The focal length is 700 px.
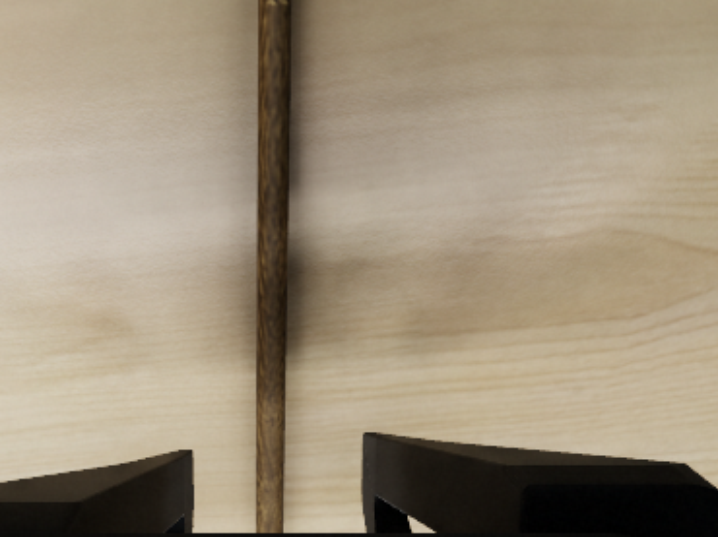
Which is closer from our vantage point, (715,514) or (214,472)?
(715,514)

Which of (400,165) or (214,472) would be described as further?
(214,472)

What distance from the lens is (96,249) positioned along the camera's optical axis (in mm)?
135

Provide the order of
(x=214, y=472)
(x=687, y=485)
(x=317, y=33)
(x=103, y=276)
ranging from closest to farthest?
(x=687, y=485)
(x=317, y=33)
(x=103, y=276)
(x=214, y=472)

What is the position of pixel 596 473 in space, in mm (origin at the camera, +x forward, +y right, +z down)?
(68, 21, 18)

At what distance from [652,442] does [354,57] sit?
119 millimetres

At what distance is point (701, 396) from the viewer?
174mm

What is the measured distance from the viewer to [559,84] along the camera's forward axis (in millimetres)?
128

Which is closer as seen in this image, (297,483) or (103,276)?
(103,276)

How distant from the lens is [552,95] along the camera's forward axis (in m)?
0.129

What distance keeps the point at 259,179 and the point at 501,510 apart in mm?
74

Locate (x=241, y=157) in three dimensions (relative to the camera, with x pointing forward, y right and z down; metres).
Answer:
(0.128, -0.022, -0.021)

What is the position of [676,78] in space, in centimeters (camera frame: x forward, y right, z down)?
(13.1, 5.6, -3.4)

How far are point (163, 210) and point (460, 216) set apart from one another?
0.190ft

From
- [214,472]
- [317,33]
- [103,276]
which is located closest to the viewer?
[317,33]

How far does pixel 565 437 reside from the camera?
176 mm

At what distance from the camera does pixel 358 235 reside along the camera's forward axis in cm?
14.0

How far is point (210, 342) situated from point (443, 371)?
0.169ft

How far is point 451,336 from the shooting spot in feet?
0.513

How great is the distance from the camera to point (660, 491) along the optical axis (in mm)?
67

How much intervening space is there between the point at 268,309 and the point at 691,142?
0.279ft

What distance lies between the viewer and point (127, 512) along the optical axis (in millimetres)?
81

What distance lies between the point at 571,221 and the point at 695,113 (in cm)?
2.9
